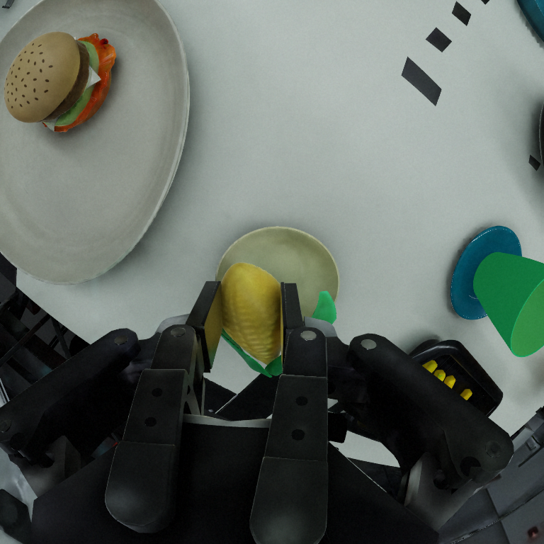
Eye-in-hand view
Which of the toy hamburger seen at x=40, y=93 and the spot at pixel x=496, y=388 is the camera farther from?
The spot at pixel x=496, y=388
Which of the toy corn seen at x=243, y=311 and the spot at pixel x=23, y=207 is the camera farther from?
The spot at pixel x=23, y=207
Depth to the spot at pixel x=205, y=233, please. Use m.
0.200 meters
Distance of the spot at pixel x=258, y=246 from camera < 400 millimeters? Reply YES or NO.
YES
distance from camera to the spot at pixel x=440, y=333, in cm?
24.0 centimeters
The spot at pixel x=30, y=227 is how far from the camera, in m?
0.188 meters
